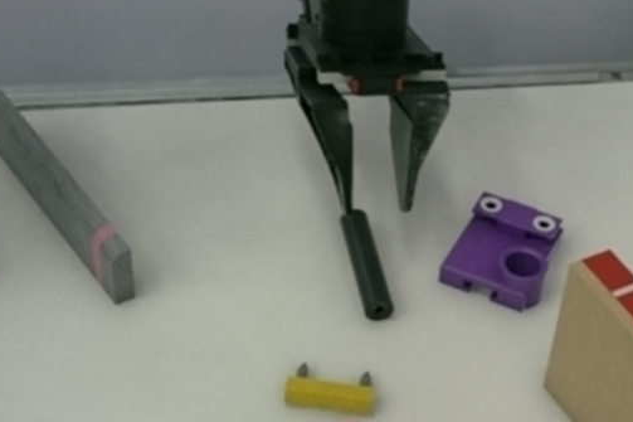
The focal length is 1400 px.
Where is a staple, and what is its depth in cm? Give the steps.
Location: (354, 403)
Endpoints: (287, 382), (373, 393)
Size in pixels = sqrt((373 - 287)^2 + (393 - 382)^2) = 87 px
True size: about 5.4 cm
Distance = focal length * true size / size in pixels = 1400 * 5.4 / 87 = 86.9 cm
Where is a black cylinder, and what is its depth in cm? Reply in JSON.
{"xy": [365, 243], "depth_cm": 94.7}
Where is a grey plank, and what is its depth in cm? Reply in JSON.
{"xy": [9, 122], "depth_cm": 95.2}
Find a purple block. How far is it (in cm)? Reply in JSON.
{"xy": [519, 256], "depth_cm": 95.4}
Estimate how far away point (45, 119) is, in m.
1.024
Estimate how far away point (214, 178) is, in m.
1.003
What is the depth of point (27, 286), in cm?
90.9
